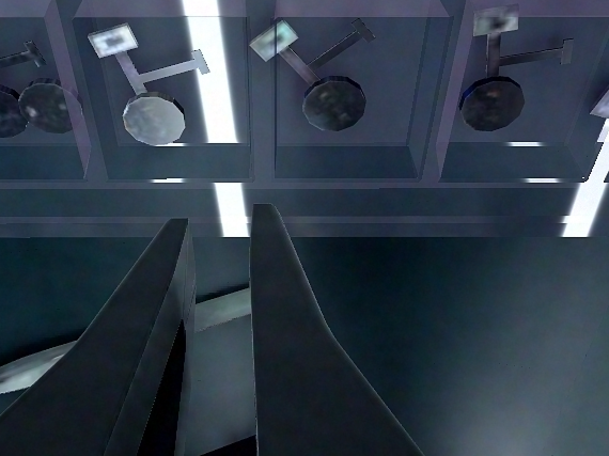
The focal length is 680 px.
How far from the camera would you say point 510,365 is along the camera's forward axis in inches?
8.62

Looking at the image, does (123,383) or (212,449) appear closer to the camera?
(123,383)

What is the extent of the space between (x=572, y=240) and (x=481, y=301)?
31mm

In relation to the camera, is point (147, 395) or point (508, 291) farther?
point (508, 291)

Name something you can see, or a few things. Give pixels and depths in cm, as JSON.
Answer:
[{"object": "small electronic component", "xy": [347, 96], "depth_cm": 13.5}]

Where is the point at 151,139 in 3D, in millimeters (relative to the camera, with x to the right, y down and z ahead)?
(-32, -19, 141)

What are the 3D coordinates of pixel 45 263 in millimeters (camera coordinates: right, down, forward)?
(-68, 9, 176)

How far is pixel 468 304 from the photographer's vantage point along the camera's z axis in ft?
0.64

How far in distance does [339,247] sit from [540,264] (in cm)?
5.4

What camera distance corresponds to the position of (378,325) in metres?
0.20

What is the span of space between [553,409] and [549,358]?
0.110 feet

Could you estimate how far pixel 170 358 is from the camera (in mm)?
95

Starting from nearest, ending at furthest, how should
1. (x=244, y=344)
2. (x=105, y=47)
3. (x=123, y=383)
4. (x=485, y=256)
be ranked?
(x=123, y=383) → (x=105, y=47) → (x=485, y=256) → (x=244, y=344)

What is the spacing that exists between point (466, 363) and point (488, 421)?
40mm

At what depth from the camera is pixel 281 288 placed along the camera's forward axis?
76 mm

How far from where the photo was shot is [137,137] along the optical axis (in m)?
0.14

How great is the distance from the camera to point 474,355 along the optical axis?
214mm

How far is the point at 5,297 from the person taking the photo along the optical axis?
0.609 ft
